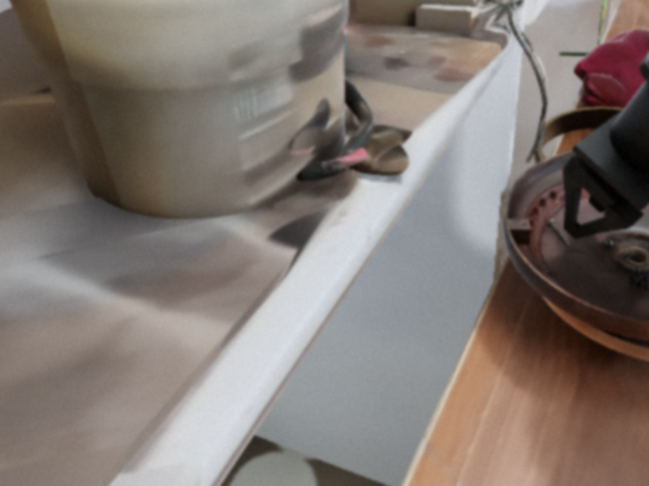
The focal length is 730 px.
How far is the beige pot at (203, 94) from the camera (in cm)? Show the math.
True size: about 13.7 cm
Edge pixels: (32, 57), (343, 50)
Size in pixels = sqrt((343 - 32)^2 + (57 - 50)^2) = 311 px
Distance from the camera = focal length * true size / size in pixels = 730 * 13.7 / 311 = 32.2 cm
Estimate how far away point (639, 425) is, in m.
0.537
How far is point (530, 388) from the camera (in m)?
0.564
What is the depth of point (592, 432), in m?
0.532
